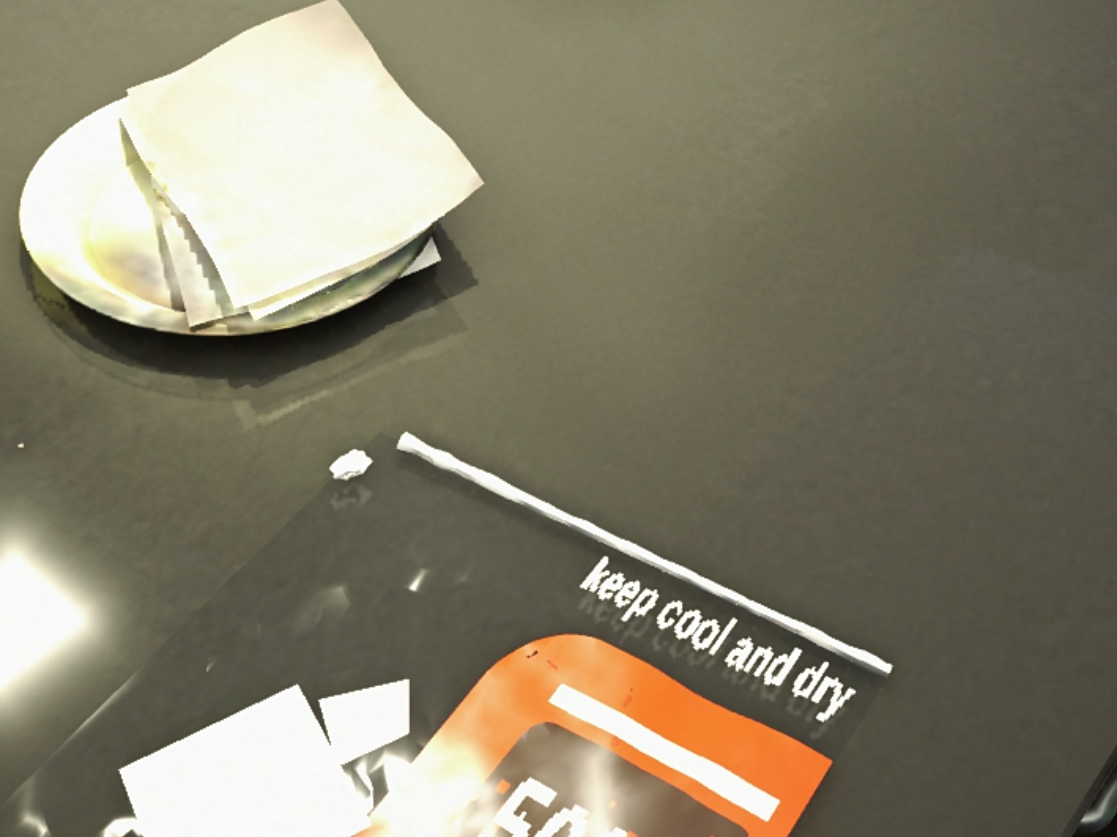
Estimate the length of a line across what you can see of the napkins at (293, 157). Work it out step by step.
Actual size ≈ 13.8 cm
Edges: (162, 222), (409, 101)
Apparent size = √((409 - 162)² + (222 - 101)²) = 275 px
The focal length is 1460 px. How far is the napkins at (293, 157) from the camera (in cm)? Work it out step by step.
Distance from the camera = focal length × actual size / apparent size = 1460 × 13.8 / 275 = 73.3 cm
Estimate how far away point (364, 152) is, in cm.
69.8
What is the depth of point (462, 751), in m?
0.51
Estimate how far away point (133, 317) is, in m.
0.65
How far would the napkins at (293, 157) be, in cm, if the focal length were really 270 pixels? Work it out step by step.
Distance from the camera = focal length × actual size / apparent size = 270 × 13.8 / 275 = 13.5 cm
